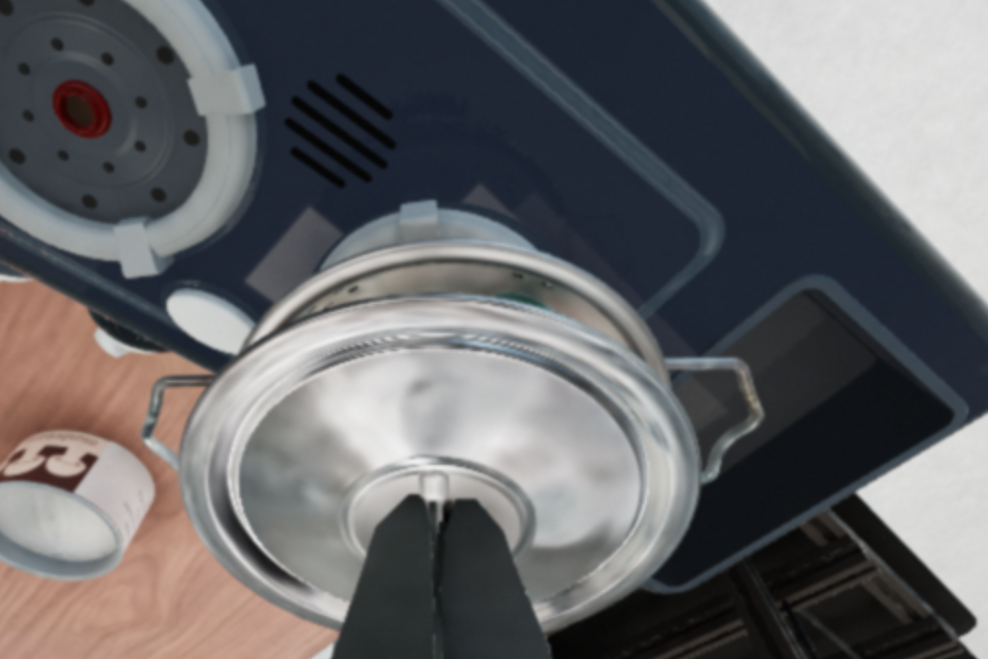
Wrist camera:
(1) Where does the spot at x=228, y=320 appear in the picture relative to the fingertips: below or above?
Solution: above
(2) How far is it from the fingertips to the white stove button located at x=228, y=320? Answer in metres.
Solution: 0.092 metres
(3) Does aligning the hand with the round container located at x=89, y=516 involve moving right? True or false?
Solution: false
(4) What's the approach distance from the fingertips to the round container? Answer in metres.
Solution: 0.092 metres
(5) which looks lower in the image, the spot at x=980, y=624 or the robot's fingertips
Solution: the spot at x=980, y=624
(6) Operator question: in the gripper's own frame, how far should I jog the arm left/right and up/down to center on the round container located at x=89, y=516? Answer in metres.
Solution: left 0.154 metres, down 0.116 metres
